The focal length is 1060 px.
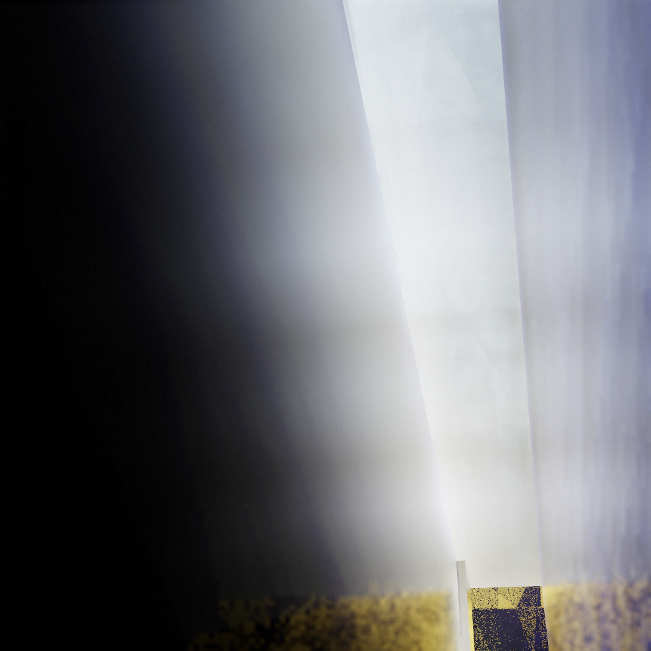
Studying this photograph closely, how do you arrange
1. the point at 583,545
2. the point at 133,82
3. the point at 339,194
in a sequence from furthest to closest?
1. the point at 339,194
2. the point at 583,545
3. the point at 133,82

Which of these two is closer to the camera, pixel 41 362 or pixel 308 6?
pixel 41 362

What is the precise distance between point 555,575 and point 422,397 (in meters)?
0.403

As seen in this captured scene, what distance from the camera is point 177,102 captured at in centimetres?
33.6

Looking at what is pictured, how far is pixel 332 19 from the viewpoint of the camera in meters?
0.745

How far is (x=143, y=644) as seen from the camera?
0.259m

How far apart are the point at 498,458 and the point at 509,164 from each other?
19.08 inches

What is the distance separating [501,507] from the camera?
140.3 centimetres

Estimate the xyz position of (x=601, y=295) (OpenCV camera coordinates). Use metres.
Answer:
(0.066, -0.007, 0.254)

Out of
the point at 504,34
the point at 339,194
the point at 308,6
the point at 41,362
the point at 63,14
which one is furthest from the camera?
the point at 504,34

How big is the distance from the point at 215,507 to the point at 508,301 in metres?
0.786

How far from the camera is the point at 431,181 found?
0.961 m

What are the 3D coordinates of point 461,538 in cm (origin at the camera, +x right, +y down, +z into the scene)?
(19.0, 29.7, 147.4)

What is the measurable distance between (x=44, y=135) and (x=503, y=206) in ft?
2.581

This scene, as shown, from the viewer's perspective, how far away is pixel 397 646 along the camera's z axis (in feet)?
2.457

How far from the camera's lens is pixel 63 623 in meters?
0.216

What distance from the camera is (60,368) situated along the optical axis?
0.744 ft

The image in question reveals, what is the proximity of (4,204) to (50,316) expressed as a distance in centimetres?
2.8

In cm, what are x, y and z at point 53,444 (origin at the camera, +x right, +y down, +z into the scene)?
(-5.6, 2.5, 21.9)

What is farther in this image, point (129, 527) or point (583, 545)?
point (583, 545)

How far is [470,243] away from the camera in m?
1.021

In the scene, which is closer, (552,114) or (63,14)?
(63,14)

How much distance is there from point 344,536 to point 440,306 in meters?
0.549
